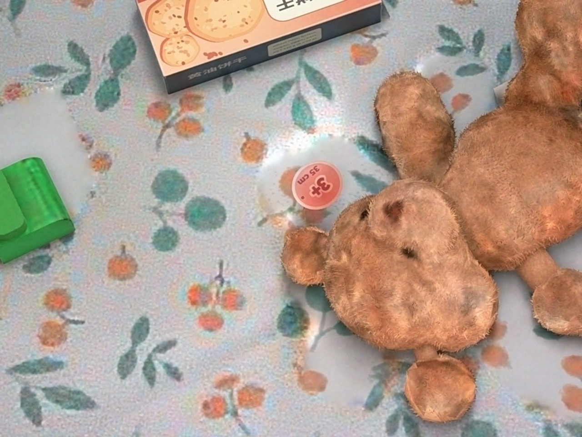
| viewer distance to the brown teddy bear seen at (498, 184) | 1.63 m |
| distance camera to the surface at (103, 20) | 1.78 m |
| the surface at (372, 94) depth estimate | 1.75 m |
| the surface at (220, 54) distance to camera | 1.71 m |
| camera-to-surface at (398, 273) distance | 1.59 m |
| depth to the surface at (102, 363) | 1.68 m |
